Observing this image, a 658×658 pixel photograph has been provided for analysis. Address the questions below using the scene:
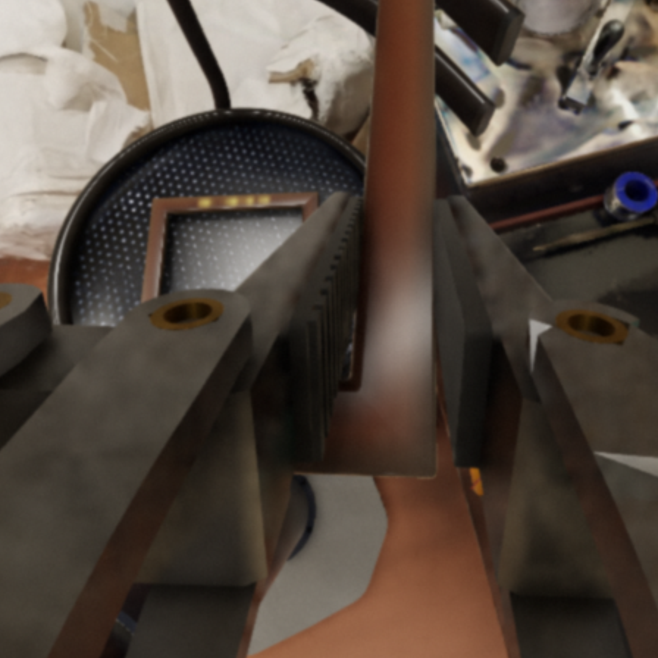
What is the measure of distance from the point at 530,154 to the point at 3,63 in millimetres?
1045

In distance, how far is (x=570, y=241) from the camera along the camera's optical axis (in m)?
0.28

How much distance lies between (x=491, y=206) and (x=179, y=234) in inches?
13.20

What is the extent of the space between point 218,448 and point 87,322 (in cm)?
52.6

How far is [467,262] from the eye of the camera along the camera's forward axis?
6.7cm

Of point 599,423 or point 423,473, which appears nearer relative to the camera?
point 599,423

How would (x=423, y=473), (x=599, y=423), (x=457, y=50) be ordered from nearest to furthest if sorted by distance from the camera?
1. (x=599, y=423)
2. (x=423, y=473)
3. (x=457, y=50)

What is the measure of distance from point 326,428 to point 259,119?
532mm

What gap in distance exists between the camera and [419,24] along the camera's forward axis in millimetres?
119

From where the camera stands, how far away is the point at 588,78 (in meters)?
0.32

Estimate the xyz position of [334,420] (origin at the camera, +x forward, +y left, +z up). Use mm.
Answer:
(94, -2, -17)

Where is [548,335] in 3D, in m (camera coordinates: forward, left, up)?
(0.037, -0.019, 0.000)

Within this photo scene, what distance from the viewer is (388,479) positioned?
4.006 feet

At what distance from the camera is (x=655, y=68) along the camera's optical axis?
32.2cm

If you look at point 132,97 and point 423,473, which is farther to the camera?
point 132,97

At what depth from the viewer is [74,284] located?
0.53 meters

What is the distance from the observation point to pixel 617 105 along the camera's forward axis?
321mm

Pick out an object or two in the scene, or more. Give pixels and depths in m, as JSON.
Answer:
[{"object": "blue hollow cylinder", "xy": [641, 184], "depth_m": 0.273}]
